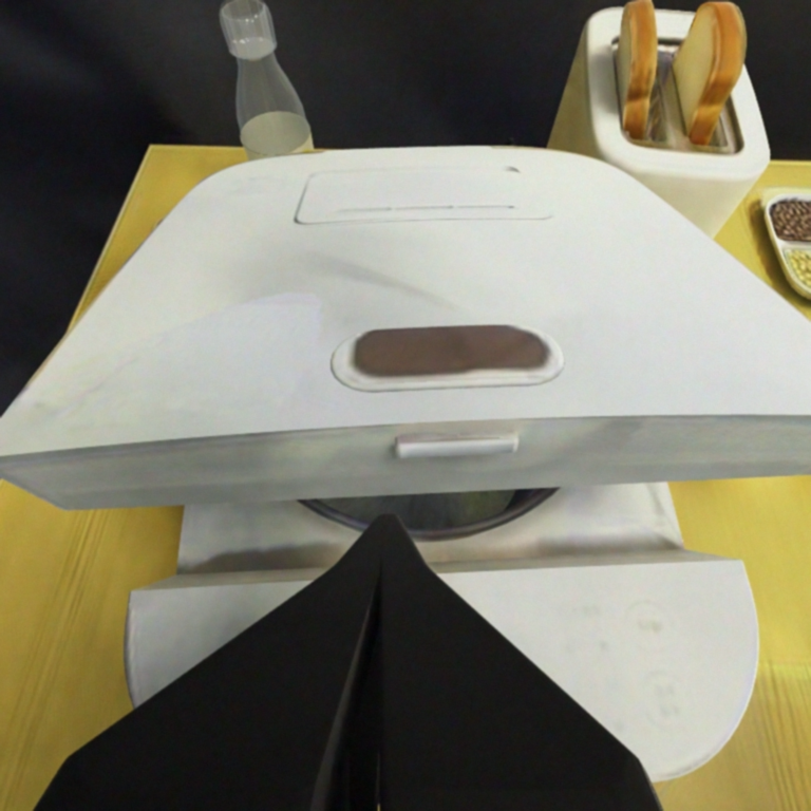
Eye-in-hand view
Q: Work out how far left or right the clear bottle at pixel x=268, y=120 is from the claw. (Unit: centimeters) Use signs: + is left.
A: 11.6
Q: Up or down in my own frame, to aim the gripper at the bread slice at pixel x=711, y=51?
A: up
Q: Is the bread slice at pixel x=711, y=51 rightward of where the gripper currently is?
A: yes
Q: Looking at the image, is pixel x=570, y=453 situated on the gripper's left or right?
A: right
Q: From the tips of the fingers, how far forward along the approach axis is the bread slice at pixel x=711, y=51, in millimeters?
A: 288
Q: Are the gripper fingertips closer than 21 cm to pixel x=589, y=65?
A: no
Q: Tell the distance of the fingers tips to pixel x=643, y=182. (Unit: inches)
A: 13.1
